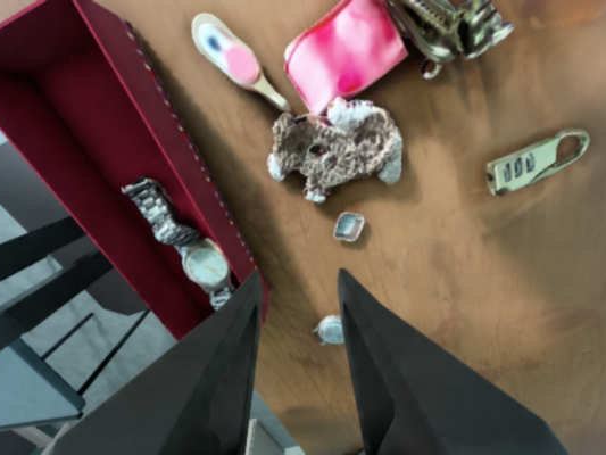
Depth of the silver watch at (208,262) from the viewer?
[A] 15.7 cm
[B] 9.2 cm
A
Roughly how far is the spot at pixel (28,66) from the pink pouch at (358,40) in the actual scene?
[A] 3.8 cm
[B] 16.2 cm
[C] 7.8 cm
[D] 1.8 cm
B
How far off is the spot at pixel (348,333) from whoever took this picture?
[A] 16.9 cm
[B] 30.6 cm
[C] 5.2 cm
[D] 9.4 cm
D
